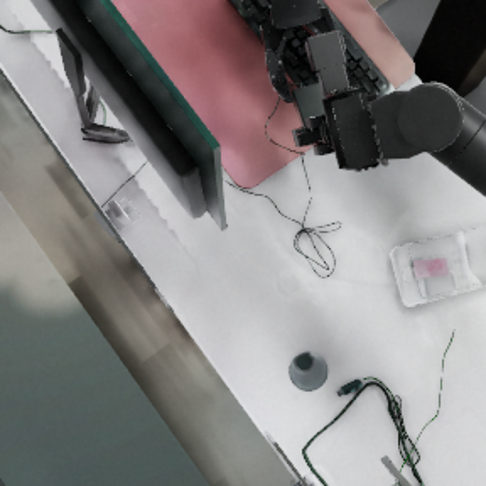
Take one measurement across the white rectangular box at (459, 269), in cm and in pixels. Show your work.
Actual span ≈ 10.5 cm
Edge pixels: (449, 232), (465, 291)
Apparent span = √((465 − 449)² + (291 − 232)²) = 61 px
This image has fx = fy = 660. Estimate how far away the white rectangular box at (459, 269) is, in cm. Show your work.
Depth = focal length × actual span ÷ apparent span = 660 × 10.5 ÷ 61 = 113.6 cm
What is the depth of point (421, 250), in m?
1.135
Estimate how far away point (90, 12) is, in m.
0.813
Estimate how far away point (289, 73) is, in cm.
118.2
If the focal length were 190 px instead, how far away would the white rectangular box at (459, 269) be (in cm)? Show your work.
Depth = focal length × actual span ÷ apparent span = 190 × 10.5 ÷ 61 = 32.7 cm
